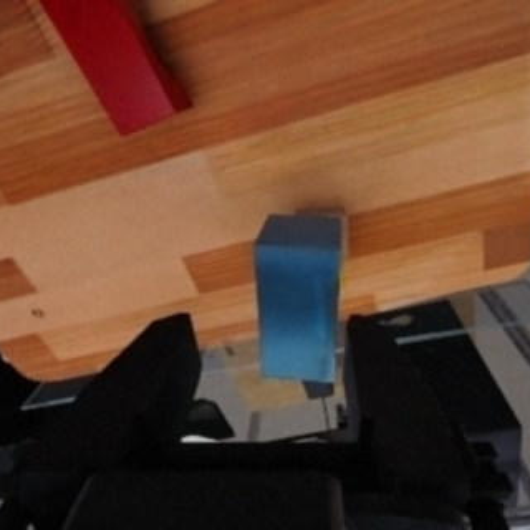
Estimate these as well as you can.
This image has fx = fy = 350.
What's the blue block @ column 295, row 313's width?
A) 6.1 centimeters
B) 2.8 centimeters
B) 2.8 centimeters
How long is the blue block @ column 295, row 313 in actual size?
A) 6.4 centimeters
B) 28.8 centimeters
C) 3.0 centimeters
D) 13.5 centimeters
A) 6.4 centimeters
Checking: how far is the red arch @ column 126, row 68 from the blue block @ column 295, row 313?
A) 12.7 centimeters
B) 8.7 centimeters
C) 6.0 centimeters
A) 12.7 centimeters
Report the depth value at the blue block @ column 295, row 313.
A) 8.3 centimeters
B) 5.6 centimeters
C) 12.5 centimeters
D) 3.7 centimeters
C) 12.5 centimeters
